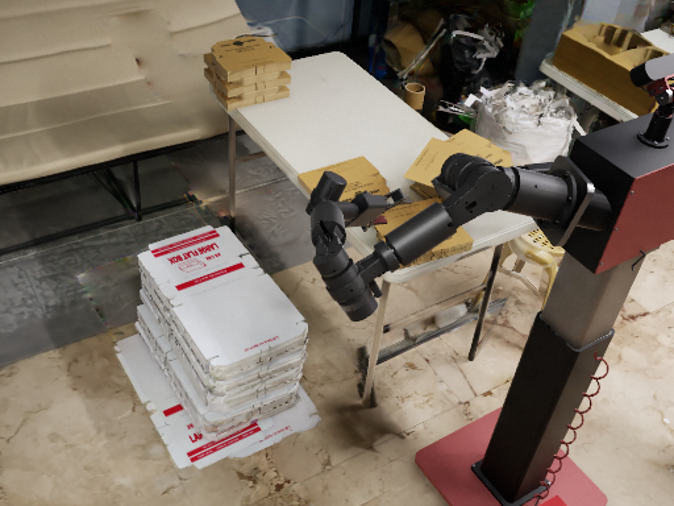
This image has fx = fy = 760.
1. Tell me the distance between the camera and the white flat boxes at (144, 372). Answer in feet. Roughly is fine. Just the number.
9
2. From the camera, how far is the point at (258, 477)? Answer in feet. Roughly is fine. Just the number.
8
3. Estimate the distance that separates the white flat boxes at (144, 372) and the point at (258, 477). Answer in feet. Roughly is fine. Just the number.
2
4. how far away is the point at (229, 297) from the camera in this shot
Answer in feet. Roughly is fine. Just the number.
9
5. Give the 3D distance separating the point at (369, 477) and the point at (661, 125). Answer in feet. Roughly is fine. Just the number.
5
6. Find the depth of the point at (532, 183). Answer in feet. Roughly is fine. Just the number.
5
